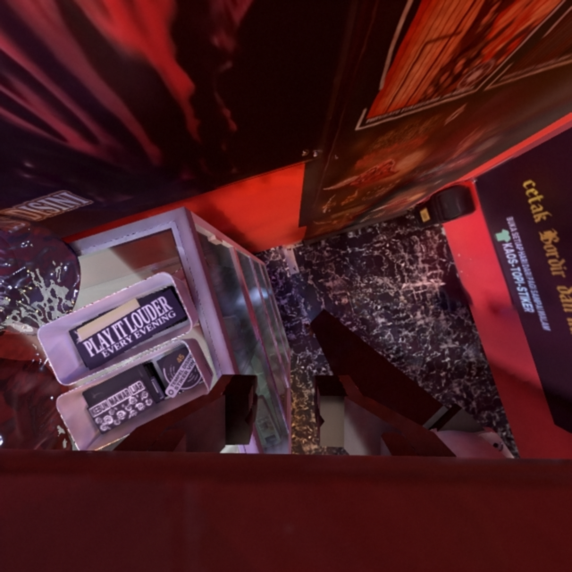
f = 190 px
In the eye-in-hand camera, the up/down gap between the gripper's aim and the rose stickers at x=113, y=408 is 13.5 centimeters down.
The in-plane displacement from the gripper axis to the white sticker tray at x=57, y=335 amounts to 32.2 centimeters left and 2.8 centimeters down.
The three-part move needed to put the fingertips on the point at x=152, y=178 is 23.5 centimeters left, 22.5 centimeters up and 24.2 centimeters forward.
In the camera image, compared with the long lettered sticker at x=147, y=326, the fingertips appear lower.
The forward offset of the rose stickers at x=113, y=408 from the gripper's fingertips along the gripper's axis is 17.9 centimeters.
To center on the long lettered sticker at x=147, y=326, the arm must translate left.
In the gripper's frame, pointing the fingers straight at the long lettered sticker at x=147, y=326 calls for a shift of 19.9 centimeters left and 1.6 centimeters down.
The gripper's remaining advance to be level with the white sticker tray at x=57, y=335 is 17.2 centimeters.
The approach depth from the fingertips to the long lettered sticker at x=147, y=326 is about 17.9 centimeters.
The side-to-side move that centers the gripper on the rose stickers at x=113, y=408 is 25.1 centimeters left.
